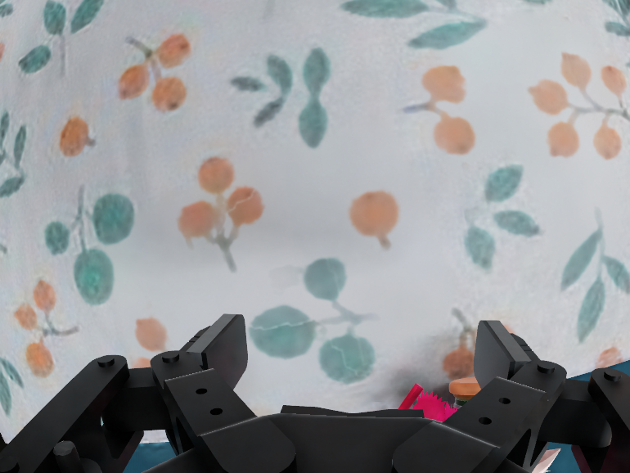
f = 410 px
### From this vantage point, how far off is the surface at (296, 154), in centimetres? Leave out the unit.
21.7

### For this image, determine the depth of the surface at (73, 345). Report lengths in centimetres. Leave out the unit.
24.3

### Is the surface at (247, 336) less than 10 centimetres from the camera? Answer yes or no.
No

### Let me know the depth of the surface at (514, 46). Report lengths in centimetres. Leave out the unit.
19.9

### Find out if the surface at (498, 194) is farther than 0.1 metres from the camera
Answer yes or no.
Yes

